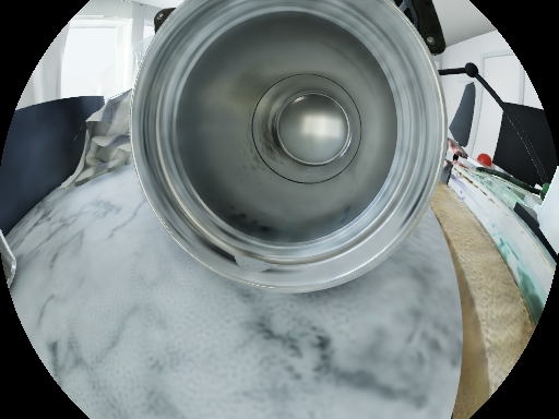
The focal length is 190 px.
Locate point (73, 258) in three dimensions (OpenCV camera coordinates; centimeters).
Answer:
(-10.6, 2.5, 5.7)

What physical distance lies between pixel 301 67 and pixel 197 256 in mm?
110

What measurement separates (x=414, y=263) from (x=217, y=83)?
11.8 centimetres

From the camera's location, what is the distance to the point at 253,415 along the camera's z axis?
2.6 cm

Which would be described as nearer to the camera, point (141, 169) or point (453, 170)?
point (141, 169)

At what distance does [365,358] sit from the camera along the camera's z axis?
1.50 inches

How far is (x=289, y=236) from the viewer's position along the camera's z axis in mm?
78

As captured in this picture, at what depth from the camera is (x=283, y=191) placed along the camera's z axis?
4.63 inches

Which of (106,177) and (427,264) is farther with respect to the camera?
(106,177)

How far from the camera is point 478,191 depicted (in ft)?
0.458

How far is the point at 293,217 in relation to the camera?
0.090 metres

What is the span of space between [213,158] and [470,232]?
0.223 m

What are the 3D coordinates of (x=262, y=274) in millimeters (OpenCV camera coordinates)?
(-6, 22, 65)

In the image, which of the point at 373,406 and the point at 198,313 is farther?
the point at 198,313

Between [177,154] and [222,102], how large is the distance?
0.037 meters

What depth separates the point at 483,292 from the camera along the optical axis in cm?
6.8

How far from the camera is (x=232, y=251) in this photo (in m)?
0.073

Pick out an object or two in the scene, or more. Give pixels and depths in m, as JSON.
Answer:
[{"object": "gray cup", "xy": [332, 163], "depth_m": 0.150}]
